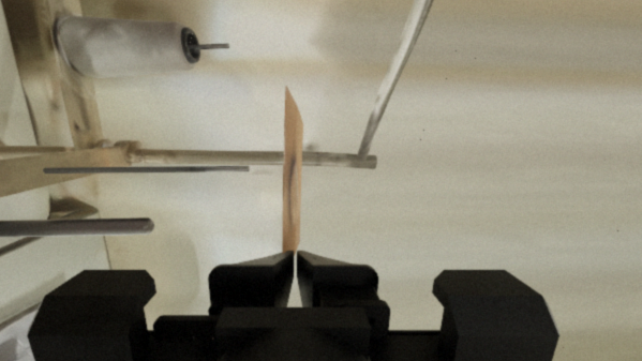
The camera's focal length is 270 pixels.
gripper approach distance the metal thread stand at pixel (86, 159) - 67 mm
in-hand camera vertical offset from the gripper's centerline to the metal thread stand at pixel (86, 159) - 60 mm up
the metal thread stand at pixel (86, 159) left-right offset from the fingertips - 186 mm to the left
